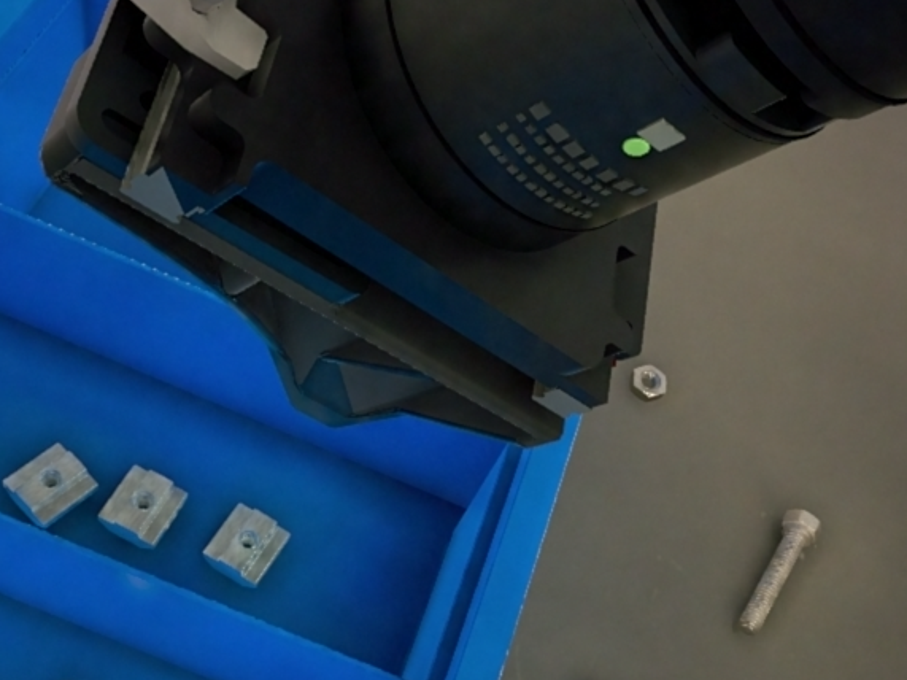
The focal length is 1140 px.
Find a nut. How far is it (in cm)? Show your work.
Location: (35, 498)
Edges: (20, 507), (80, 462)
Apparent span = √((80 − 20)² + (507 − 462)²) = 75 px
Real span ≈ 2.1 cm
Depth = focal length × real span ÷ apparent span = 1140 × 2.1 ÷ 75 = 31.9 cm
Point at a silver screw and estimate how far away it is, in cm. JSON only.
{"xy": [798, 529], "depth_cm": 39.7}
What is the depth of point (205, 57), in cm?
15.3
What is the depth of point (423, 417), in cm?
24.0
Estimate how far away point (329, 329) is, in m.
0.224
